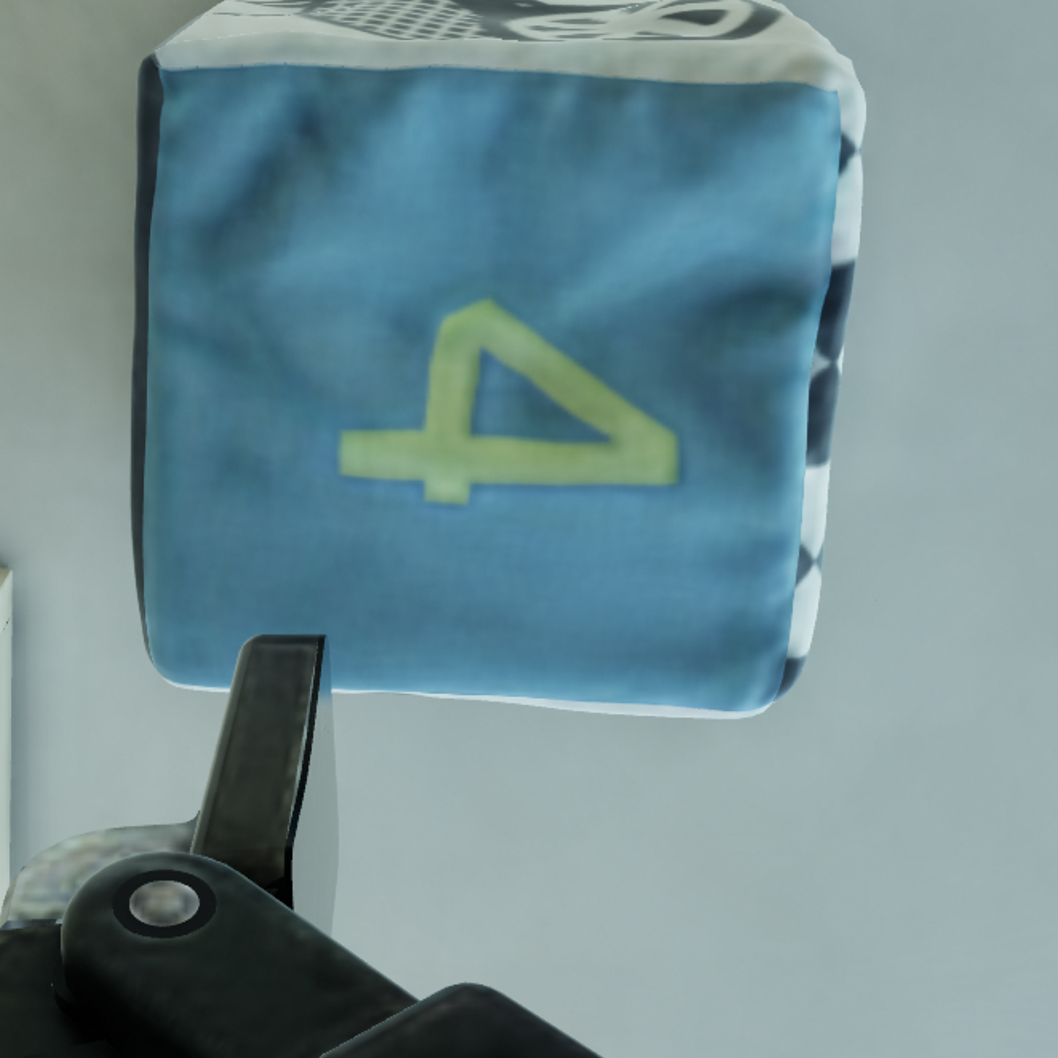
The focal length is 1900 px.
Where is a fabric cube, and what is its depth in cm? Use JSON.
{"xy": [441, 342], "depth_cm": 21.4}
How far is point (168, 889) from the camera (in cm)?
11.1
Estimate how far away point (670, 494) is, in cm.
21.3
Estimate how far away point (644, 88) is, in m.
0.203
